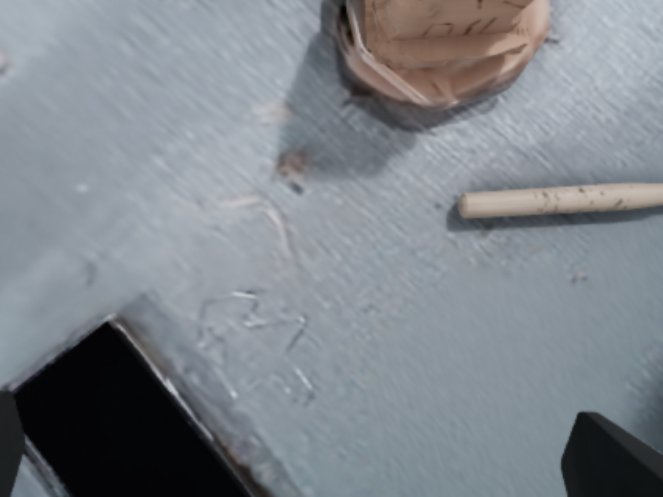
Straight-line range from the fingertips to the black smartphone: 22.0 centimetres.
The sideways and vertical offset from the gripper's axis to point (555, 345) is 13.3 centimetres right and 11.3 centimetres down.
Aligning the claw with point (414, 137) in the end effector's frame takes 6.0 centimetres right and 2.4 centimetres down.
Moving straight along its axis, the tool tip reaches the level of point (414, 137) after 21.7 centimetres.
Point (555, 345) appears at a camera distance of 30.8 centimetres.
